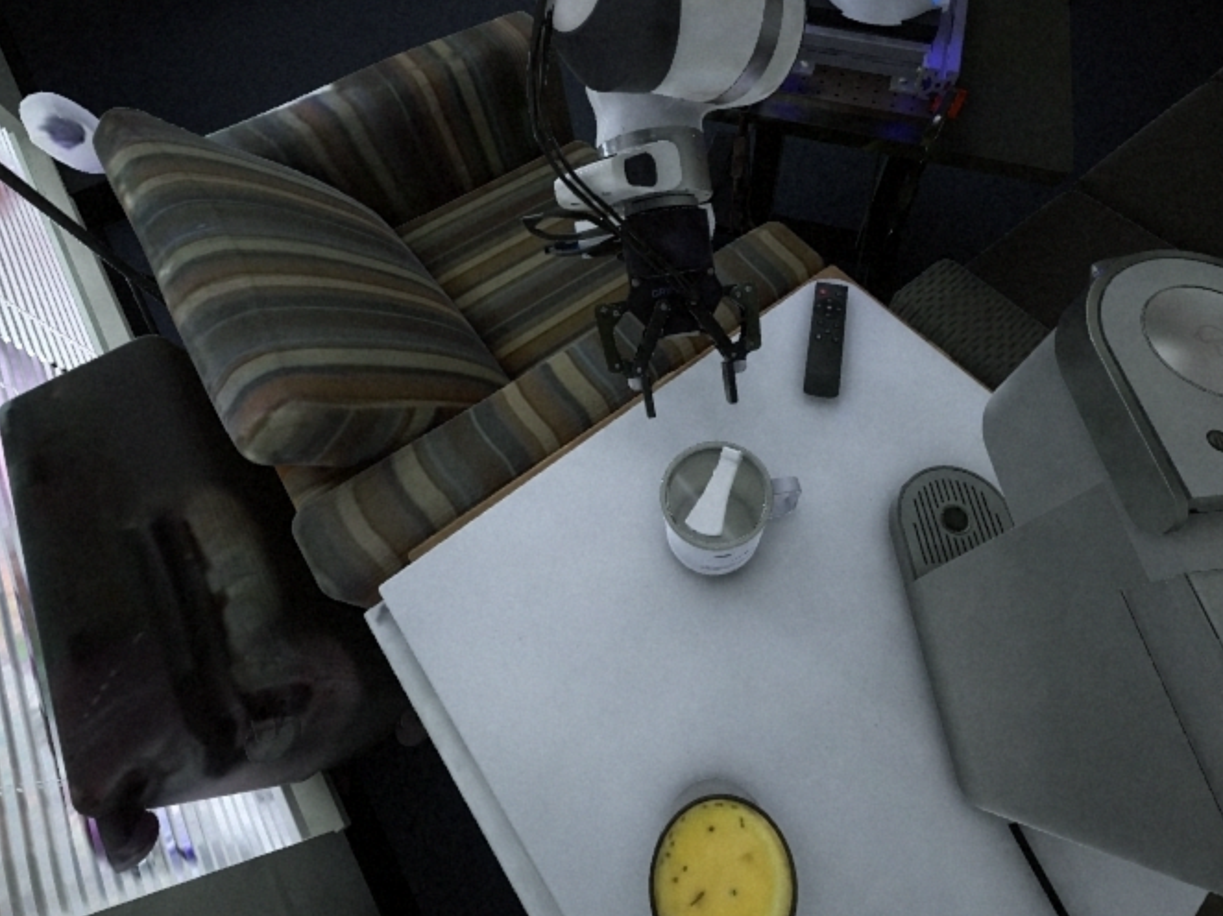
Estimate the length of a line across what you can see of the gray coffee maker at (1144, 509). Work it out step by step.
Real size: about 29.2 cm
Edges: (1144, 251), (1144, 867)
Size in pixels = 867 - 251 = 616 px
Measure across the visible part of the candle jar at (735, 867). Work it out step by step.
Real size: about 8.6 cm
Edges: (650, 867), (793, 867)
Size in pixels = 793 - 650 = 143 px
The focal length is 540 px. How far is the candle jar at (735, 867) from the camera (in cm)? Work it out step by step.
Depth = focal length * real size / size in pixels = 540 * 8.6 / 143 = 32.5 cm
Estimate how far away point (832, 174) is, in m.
1.753
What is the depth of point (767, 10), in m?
0.331
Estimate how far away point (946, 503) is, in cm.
50.5
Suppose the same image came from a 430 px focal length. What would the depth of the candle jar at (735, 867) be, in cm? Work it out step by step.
Depth = focal length * real size / size in pixels = 430 * 8.6 / 143 = 25.9 cm
